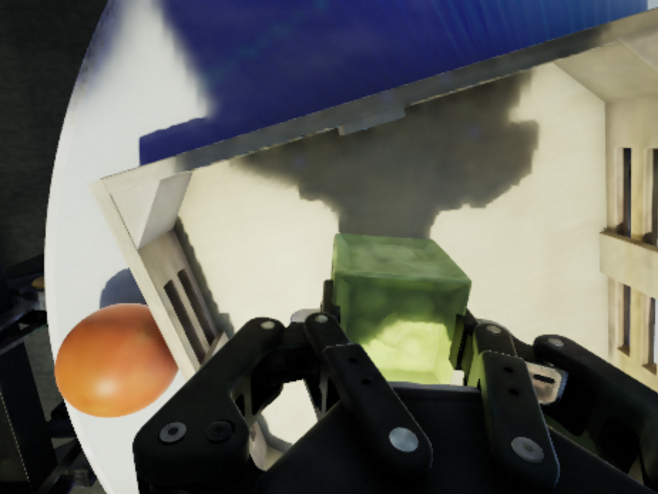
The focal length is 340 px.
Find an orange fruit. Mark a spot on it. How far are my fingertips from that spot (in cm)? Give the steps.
Where the fingertips would meet: at (384, 300), depth ≈ 17.1 cm
Orange fruit: at (126, 340), depth ≈ 20.3 cm
Forward = object depth - fingertip depth = 20.3 - 17.1 = 3.2 cm
Right of the fingertips ≈ -14.6 cm
Down from the fingertips ≈ 2.8 cm
Straight-line distance = √(forward² + right² + down²) = √(3.2² + (-14.6)² + 2.8²) = 15.2 cm
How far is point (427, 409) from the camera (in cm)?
8.7
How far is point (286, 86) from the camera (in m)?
0.21
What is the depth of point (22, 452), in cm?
35.8
